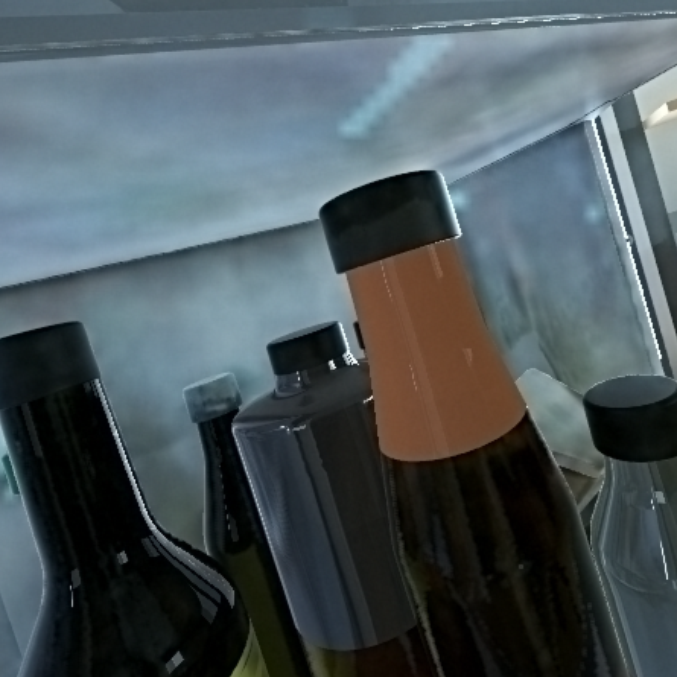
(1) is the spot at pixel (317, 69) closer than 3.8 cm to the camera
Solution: no
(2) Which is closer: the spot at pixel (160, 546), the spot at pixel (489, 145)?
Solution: spot at pixel (160, 546)
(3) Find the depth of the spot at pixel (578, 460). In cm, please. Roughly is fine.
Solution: 20
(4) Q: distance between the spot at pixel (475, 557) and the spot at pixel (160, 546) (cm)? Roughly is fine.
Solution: 10
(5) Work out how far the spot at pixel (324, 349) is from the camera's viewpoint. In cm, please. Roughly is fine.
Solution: 17
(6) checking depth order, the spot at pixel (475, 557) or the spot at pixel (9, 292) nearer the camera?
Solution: spot at pixel (475, 557)
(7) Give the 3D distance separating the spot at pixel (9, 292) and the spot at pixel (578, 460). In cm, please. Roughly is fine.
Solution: 28
